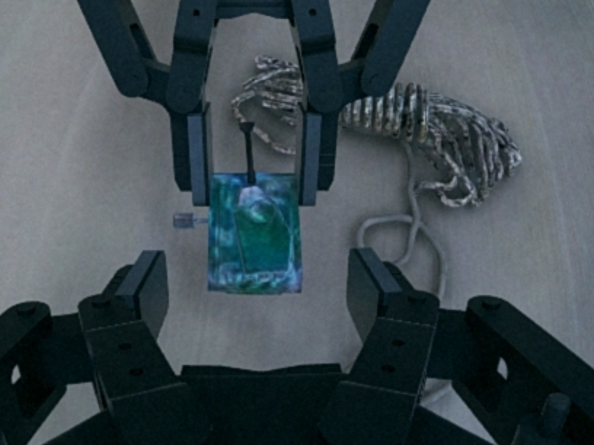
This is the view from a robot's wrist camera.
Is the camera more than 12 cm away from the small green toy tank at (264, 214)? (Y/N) Y
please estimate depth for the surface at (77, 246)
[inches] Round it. 11
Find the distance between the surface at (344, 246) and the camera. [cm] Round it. 29
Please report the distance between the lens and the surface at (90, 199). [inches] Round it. 11
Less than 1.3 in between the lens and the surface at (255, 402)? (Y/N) N
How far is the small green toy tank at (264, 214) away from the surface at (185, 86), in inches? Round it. 2
